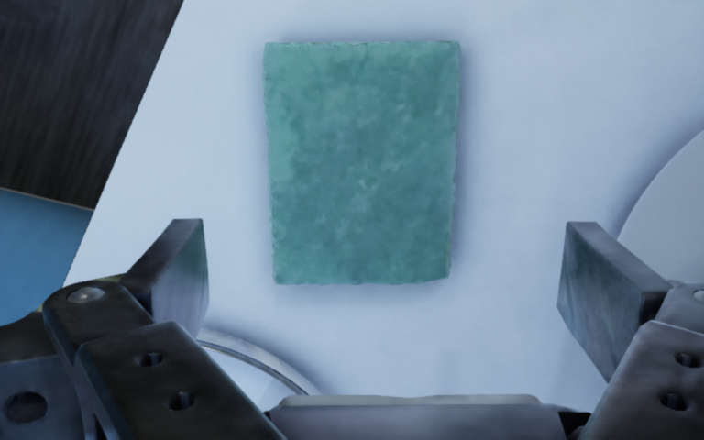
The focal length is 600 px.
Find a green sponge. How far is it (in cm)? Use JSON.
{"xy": [368, 208], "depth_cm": 19.6}
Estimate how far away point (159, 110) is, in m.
0.204
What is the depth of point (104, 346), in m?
0.065
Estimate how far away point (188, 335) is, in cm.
6.8
